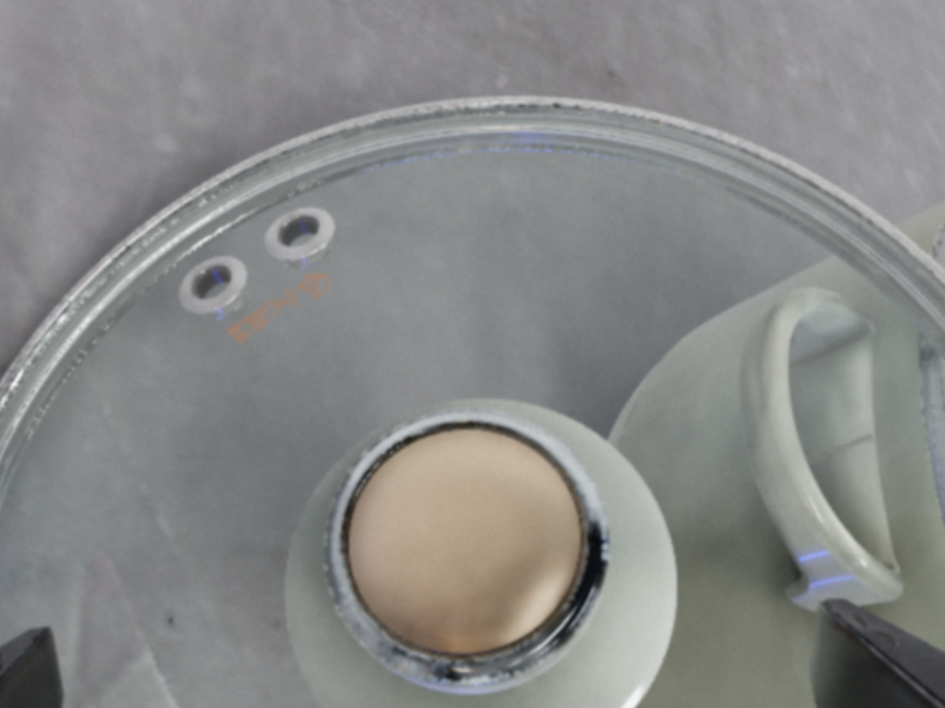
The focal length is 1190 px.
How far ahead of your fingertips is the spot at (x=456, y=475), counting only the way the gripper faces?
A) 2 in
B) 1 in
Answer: A
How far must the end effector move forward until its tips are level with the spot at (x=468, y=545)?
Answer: 2 in
